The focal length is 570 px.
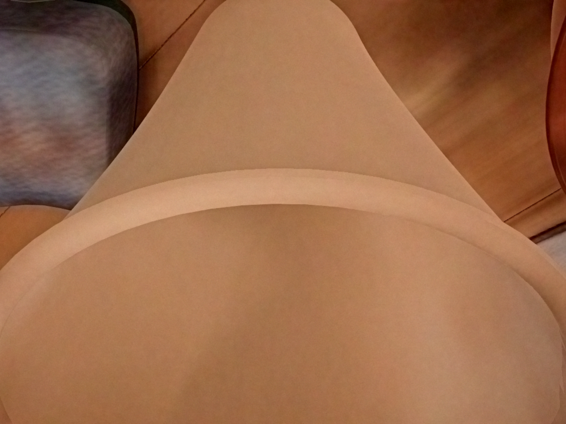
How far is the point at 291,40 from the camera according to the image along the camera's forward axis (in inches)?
4.14

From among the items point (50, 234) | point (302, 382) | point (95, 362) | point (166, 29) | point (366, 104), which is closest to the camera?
point (50, 234)

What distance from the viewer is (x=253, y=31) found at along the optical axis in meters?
0.112

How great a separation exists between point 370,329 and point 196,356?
1.57 inches

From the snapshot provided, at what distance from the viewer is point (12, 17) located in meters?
0.158

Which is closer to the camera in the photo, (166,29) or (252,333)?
(252,333)

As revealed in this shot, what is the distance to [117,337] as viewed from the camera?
0.114 metres

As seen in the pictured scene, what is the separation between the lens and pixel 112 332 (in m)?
0.113

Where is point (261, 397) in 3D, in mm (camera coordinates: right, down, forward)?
(-5, 42, 130)

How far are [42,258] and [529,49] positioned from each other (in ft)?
0.596

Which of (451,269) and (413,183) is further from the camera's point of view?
(451,269)

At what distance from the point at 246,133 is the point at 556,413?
0.061 meters

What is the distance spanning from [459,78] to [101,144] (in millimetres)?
123

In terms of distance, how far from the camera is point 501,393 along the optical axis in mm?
98

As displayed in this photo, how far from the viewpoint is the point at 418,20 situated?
0.611ft

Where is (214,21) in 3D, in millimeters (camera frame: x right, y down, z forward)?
(-16, -45, 135)

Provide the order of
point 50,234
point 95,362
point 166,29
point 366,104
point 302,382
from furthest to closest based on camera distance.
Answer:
point 166,29 → point 302,382 → point 95,362 → point 366,104 → point 50,234

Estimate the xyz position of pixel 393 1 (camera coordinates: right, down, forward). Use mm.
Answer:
(35, -67, 182)

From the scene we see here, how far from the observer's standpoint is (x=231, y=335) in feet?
0.449

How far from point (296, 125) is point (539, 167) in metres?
0.187

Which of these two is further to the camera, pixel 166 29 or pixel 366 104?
pixel 166 29

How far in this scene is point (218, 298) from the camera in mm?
141
